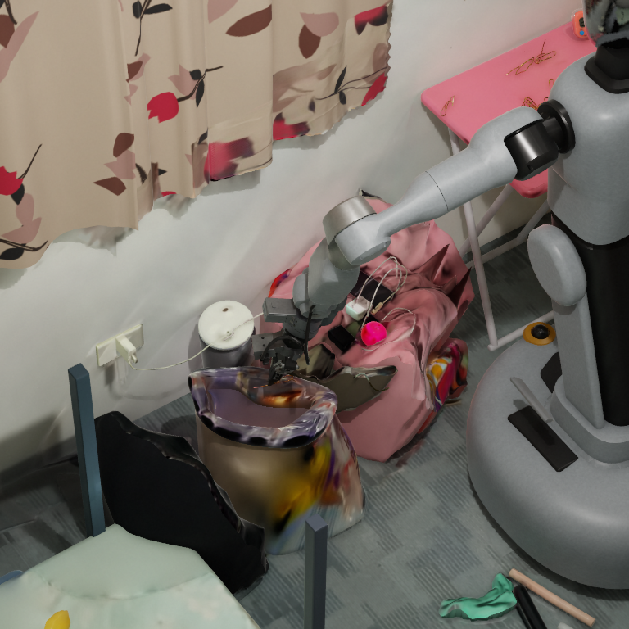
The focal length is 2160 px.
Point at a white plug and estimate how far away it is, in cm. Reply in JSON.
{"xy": [124, 346], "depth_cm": 462.3}
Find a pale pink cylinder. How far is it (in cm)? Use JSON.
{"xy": [534, 585], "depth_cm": 456.8}
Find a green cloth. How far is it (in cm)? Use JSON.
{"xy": [491, 608], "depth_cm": 453.1}
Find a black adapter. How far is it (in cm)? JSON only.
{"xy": [342, 336], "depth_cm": 464.8}
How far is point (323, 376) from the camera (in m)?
4.657
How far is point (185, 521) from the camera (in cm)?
437.5
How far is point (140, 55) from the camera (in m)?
4.021
